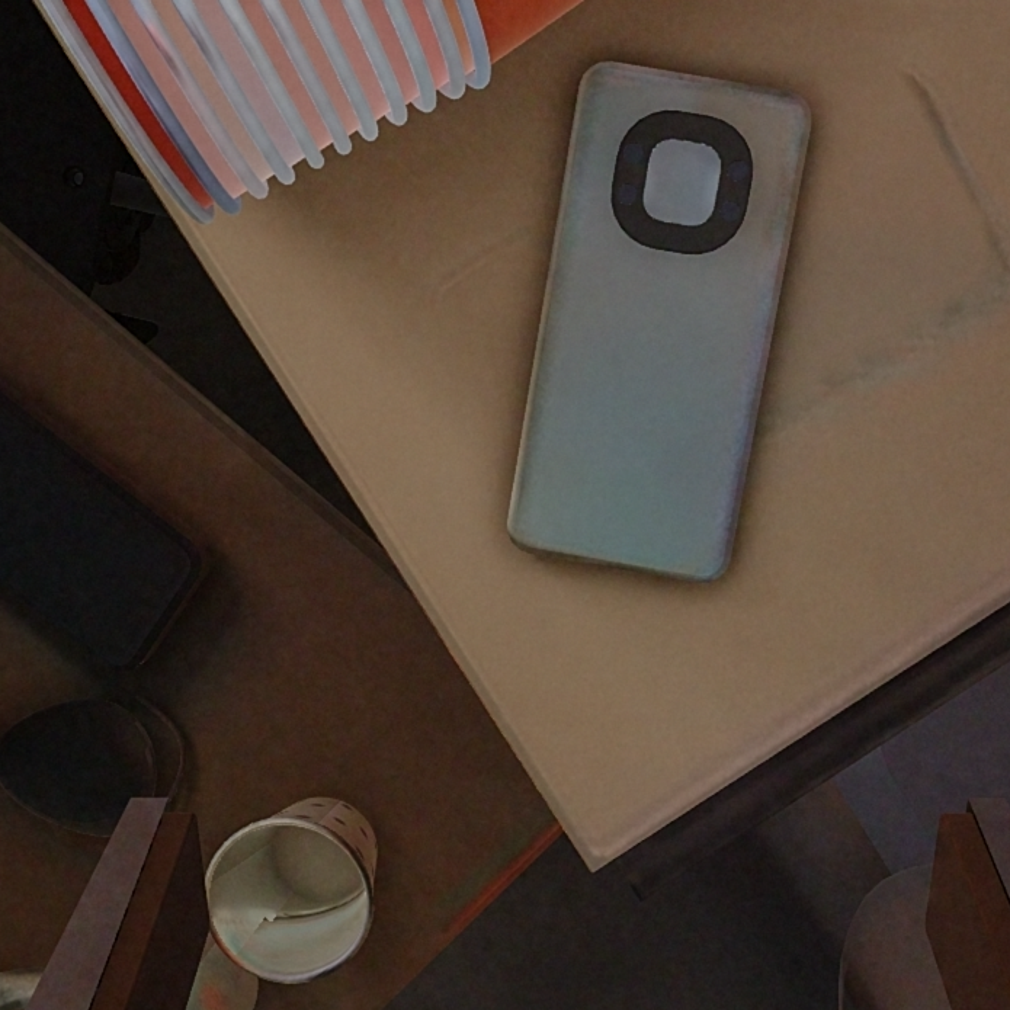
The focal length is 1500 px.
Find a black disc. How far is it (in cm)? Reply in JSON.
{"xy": [69, 782], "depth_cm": 70.6}
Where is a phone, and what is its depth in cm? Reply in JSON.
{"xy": [717, 156], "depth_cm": 47.9}
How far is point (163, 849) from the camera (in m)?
0.14
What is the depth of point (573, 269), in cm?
48.8
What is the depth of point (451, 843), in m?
0.73
